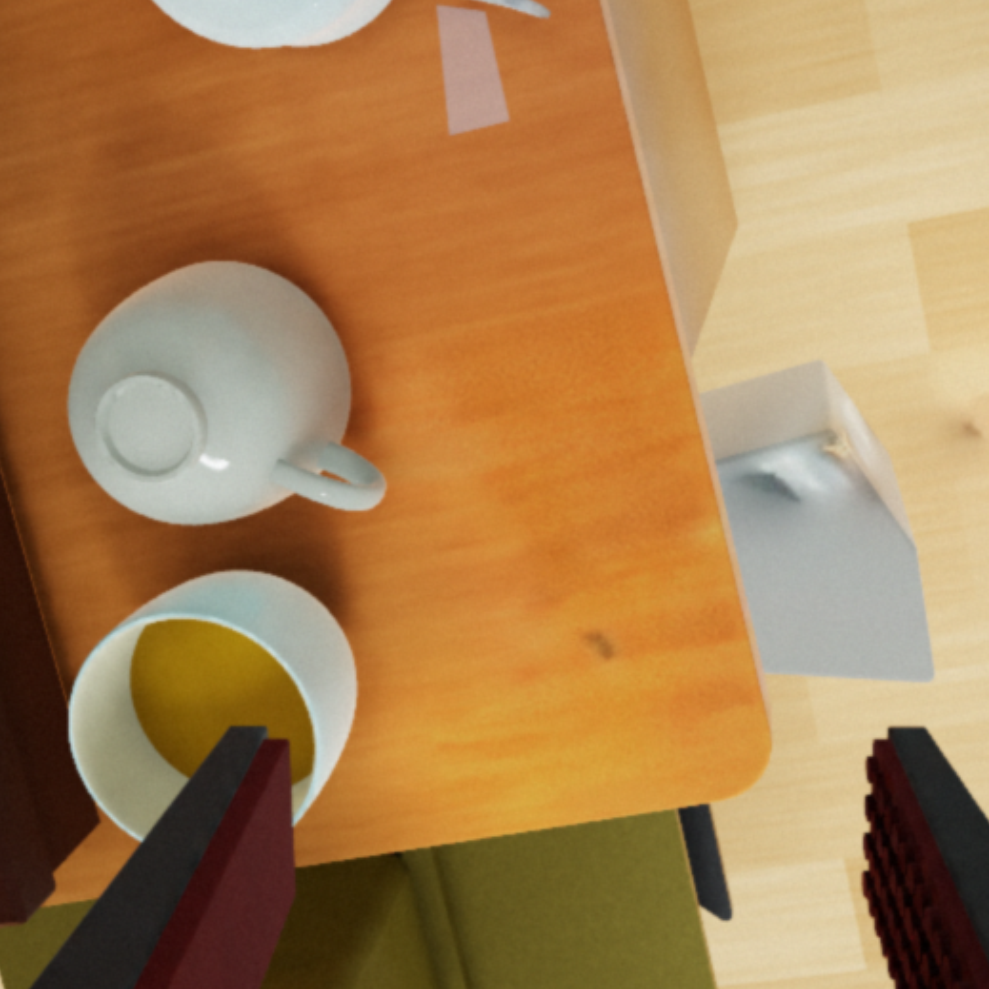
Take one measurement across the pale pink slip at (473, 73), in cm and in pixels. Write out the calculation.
Actual span: about 2.8 cm
Opposite edges: (467, 9), (479, 127)
Span in the image = sqrt((479 - 467)^2 + (127 - 9)^2) = 119 px
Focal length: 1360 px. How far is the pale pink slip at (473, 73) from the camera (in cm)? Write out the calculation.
Depth = focal length * actual span / span in the image = 1360 * 2.8 / 119 = 32.0 cm
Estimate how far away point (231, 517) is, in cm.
32.9
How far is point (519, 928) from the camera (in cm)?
90.6
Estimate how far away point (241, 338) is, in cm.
31.5
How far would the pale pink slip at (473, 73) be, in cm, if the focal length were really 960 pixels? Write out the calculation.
Depth = focal length * actual span / span in the image = 960 * 2.8 / 119 = 22.6 cm
